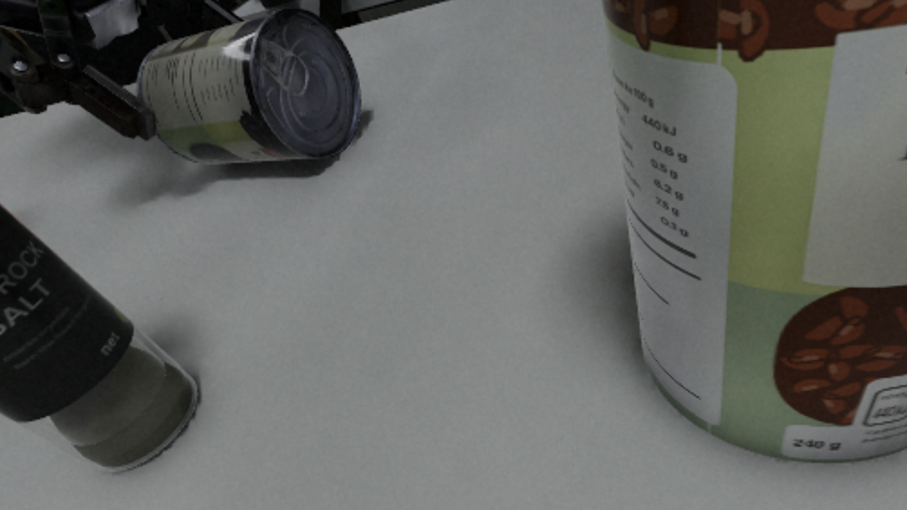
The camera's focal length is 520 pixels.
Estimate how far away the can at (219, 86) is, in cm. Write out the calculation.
Physical size ≈ 12.7 cm
Edge pixels: (137, 91), (359, 80)
Size in pixels = √((359 − 137)² + (91 − 80)²) = 222 px
Distance from the camera = focal length × physical size ÷ size in pixels = 520 × 12.7 ÷ 222 = 29.7 cm
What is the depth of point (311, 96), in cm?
28.7
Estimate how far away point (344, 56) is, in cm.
30.3
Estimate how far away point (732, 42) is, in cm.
6.2
